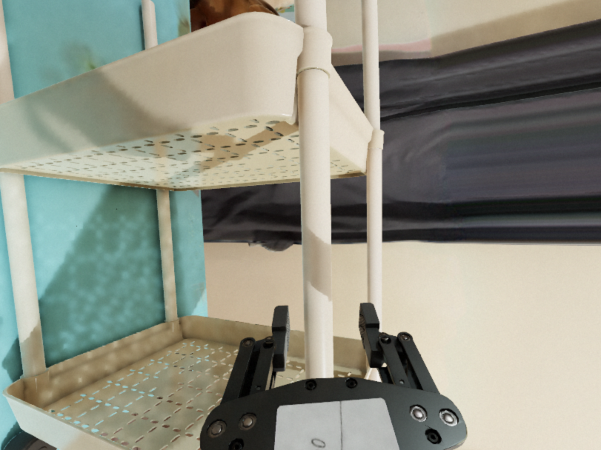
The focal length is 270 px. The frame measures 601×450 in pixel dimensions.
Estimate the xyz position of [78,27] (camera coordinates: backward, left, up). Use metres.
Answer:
(-0.428, 0.302, 0.271)

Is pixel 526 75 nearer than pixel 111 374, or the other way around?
pixel 111 374

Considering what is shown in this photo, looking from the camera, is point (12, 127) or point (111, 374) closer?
point (12, 127)

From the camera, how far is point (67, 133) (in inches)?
9.40

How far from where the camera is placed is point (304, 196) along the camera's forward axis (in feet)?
0.545

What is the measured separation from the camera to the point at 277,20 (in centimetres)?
15.3

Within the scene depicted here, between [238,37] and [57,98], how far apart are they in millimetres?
173

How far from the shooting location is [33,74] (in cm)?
38.0

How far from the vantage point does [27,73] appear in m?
0.375

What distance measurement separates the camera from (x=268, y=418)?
9.1 centimetres

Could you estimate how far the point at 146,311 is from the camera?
0.485 meters

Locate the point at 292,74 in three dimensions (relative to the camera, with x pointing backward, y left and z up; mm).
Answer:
(-161, 3, 84)

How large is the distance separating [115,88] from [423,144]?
2.442 ft

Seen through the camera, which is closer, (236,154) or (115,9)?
(236,154)

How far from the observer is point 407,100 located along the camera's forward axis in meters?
0.774

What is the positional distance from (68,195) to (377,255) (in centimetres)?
42.3

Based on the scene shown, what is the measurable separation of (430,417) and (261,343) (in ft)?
0.256
